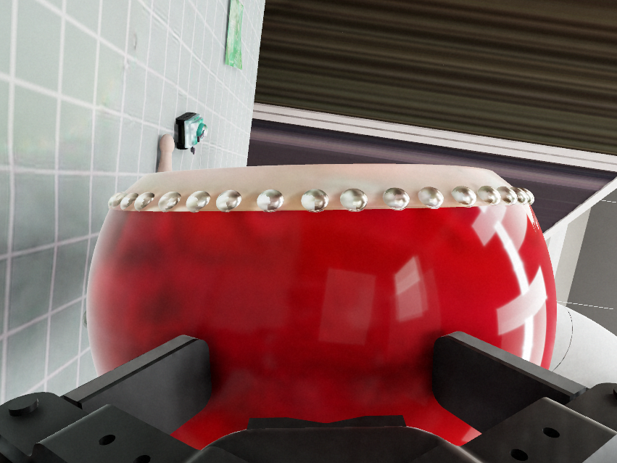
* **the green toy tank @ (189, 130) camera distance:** 44.0 cm.
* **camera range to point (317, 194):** 12.4 cm.
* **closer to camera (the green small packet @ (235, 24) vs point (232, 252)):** Point (232, 252).
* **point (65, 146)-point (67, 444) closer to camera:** Point (67, 444).
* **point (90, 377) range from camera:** 33.2 cm.
